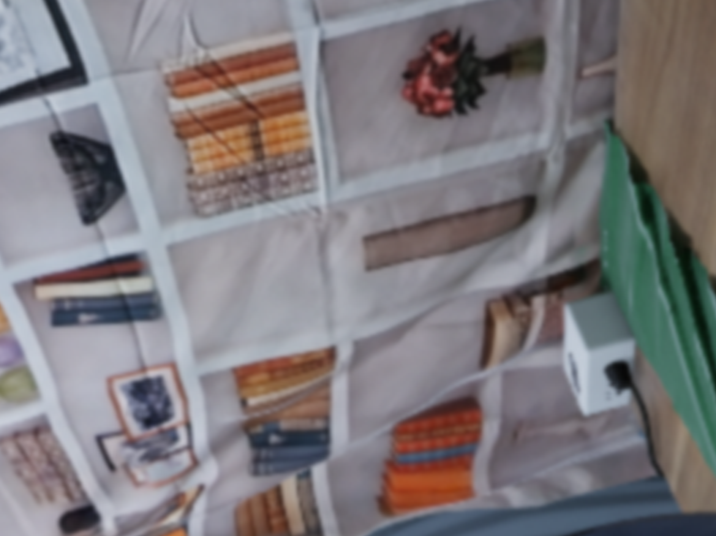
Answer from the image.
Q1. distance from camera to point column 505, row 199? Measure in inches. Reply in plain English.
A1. The depth of point column 505, row 199 is 42.4 in.

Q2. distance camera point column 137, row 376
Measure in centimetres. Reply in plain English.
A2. Measured from the camera, point column 137, row 376 is 115.5 cm away.

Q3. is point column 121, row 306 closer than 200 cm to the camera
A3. yes

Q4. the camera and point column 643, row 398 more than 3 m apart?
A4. no

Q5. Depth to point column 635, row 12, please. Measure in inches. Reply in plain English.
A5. Point column 635, row 12 lies at roughly 34.6 in from the camera.

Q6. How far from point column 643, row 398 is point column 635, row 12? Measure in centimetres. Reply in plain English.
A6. Point column 643, row 398 lies at a distance from point column 635, row 12 of about 49.8 cm.

